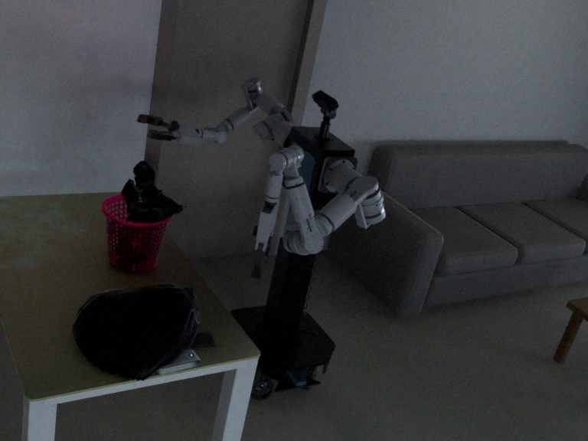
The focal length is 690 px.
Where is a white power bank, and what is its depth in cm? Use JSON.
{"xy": [182, 364], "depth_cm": 230.2}
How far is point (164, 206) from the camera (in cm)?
269.5
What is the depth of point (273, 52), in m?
4.12
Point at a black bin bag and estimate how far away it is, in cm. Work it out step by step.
Location: (158, 333)
Edge pixels: (75, 341), (199, 325)
Span in the image = √((199 - 75)² + (341 - 325)²) = 125 px
True span ≈ 40.5 cm
Depth = focal length × true span / span in the image = 690 × 40.5 / 125 = 223.6 cm
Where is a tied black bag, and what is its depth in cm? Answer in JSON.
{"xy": [140, 211], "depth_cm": 265.7}
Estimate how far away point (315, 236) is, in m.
2.51
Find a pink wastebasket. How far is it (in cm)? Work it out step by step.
Location: (145, 268)
Edge pixels: (106, 228), (160, 247)
Span in the image = √((160 - 106)² + (247 - 228)²) = 57 px
True span ≈ 22.5 cm
Depth = focal length × true span / span in the image = 690 × 22.5 / 57 = 272.4 cm
